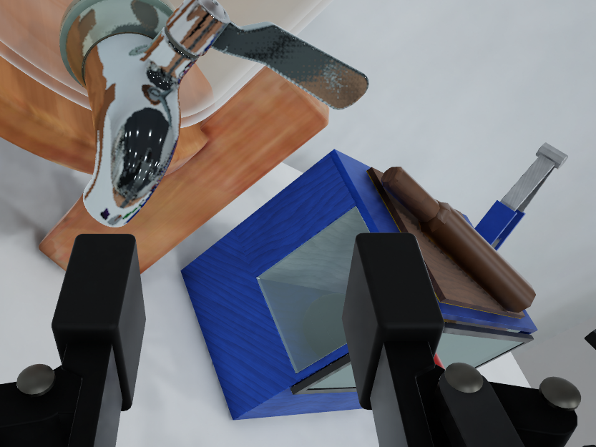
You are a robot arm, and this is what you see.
- need width of the pestle
Roughly is fine. Say it as you would aloud.
- Two centimetres.
